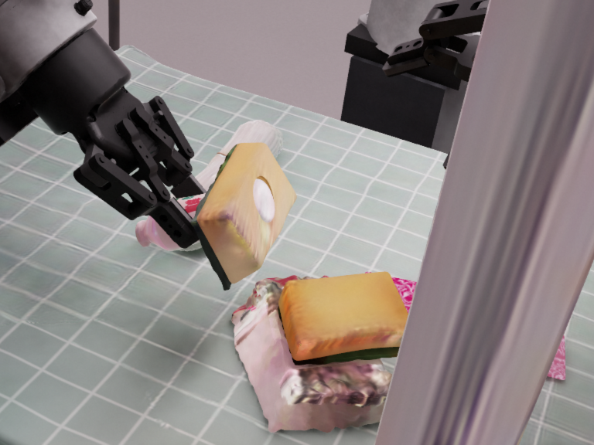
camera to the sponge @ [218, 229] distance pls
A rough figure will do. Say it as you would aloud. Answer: twenty-six inches
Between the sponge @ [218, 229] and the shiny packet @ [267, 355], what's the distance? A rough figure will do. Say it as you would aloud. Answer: six inches
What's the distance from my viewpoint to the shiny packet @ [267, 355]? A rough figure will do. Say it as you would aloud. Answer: twenty-nine inches
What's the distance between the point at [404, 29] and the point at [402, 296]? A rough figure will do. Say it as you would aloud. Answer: nineteen inches
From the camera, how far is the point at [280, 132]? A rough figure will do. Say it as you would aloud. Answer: forty inches
